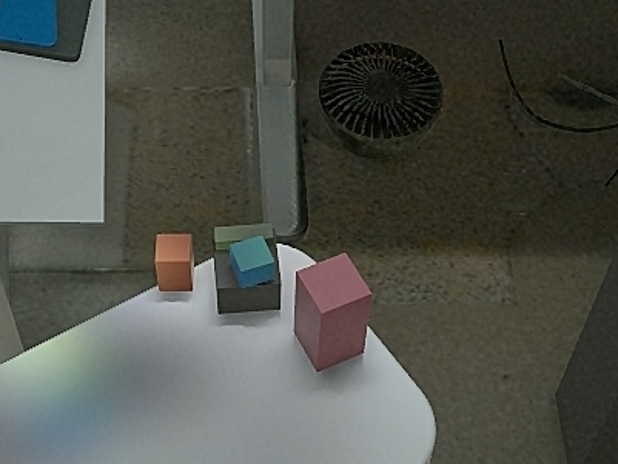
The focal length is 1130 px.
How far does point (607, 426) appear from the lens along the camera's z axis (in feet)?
4.605

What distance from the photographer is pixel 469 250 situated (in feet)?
5.838

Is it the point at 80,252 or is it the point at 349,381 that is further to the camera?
the point at 80,252

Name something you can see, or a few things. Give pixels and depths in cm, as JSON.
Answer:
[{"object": "floor fan", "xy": [370, 124], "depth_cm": 183.7}]

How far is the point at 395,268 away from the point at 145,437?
2.943 feet

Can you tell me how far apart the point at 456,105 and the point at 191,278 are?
3.574ft

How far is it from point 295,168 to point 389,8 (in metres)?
0.460

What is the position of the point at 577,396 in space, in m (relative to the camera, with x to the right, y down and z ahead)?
(0.356, 0.219, 1.512)

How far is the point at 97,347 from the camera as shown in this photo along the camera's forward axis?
37.49 inches

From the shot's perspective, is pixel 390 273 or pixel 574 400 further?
pixel 390 273

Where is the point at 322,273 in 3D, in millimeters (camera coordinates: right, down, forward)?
(11, 33, 896)

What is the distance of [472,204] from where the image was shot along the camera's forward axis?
6.027 ft

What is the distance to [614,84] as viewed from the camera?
6.609ft

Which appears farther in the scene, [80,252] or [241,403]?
[80,252]

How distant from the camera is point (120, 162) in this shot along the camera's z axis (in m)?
1.868

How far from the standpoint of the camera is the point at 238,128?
1.922 metres

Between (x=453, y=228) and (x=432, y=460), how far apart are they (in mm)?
409

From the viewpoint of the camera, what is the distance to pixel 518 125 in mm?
1946
